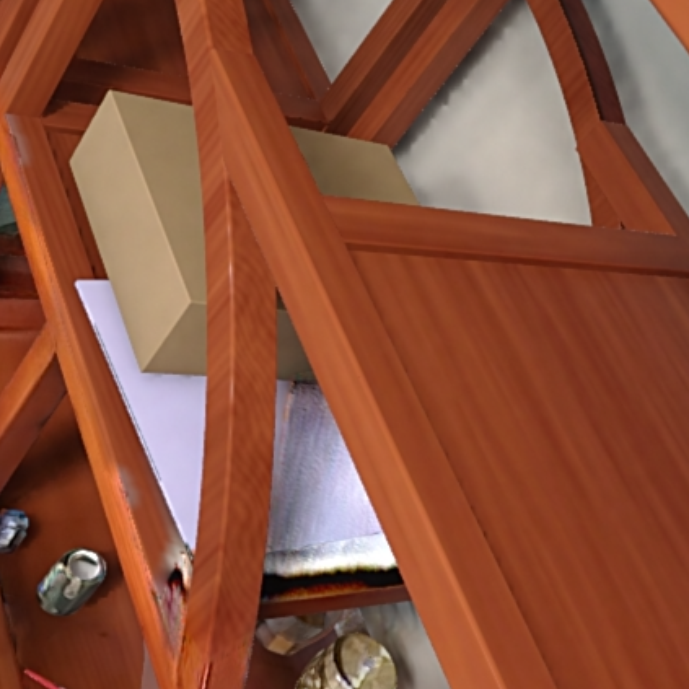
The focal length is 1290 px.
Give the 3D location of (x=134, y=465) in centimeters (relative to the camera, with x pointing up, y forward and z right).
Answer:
(-7.1, 76.7, -12.5)

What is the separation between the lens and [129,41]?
1049 mm

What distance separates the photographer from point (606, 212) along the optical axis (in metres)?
0.887

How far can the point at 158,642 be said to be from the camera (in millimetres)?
716

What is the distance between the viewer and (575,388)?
684mm

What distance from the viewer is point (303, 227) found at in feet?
2.076

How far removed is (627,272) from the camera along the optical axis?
790mm

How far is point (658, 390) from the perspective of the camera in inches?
28.59

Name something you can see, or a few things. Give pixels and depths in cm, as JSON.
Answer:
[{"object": "mottled grey-green cylinder", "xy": [85, 579], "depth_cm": 97.2}]

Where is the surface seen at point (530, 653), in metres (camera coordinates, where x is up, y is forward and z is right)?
(-0.125, 0.536, 0.075)

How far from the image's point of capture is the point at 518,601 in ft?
1.839
